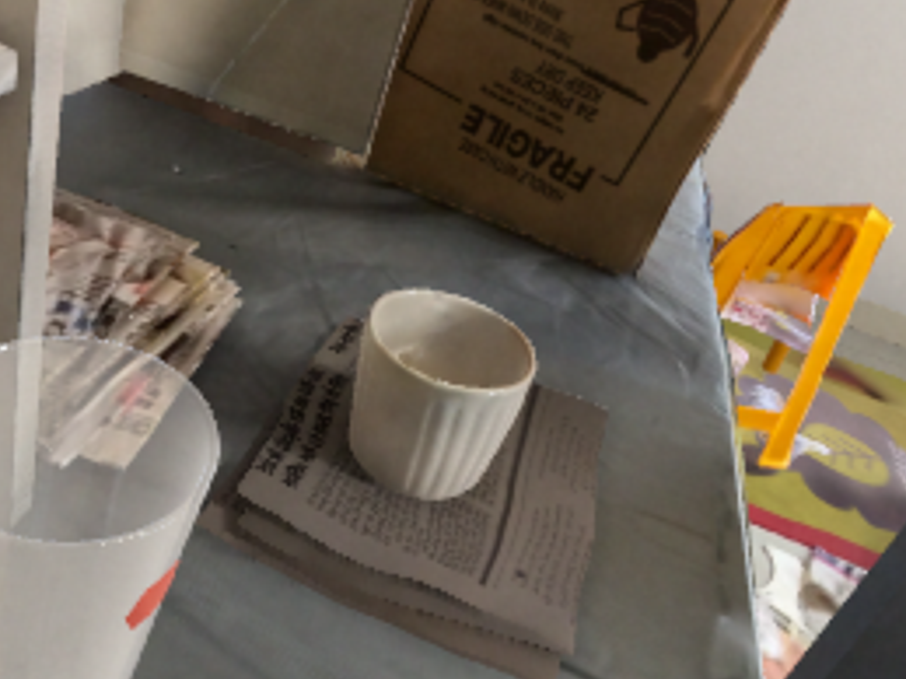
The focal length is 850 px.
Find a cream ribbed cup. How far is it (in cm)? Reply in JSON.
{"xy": [425, 383], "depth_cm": 33.9}
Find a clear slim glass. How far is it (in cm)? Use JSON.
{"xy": [68, 610], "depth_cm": 16.7}
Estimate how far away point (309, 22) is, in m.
0.623
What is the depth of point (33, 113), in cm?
23.2
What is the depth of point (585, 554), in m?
0.374
